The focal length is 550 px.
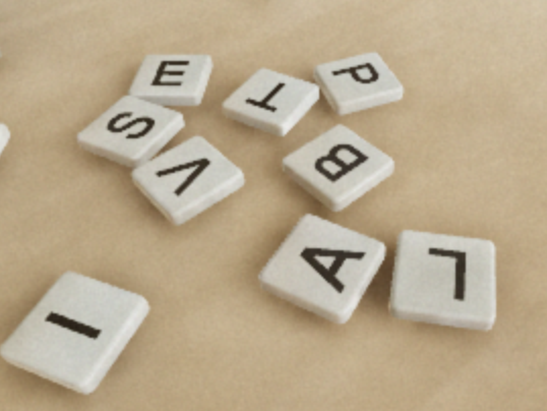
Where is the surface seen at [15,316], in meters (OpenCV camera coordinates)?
(-0.048, 0.021, 0.111)

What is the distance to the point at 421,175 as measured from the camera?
12.3 cm

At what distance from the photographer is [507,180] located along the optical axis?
0.119 metres

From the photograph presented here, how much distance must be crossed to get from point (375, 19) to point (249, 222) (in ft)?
0.289

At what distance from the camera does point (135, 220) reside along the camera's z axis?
12.4cm

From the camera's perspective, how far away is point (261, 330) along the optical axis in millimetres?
102

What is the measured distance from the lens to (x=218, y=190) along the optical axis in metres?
0.122

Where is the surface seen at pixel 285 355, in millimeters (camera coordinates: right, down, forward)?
(3, 27, 98)

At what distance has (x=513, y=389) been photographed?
88 millimetres

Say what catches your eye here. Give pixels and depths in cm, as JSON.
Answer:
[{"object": "letter tile", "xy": [336, 153], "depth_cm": 12.5}]

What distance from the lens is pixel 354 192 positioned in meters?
0.118

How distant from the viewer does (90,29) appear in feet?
0.593
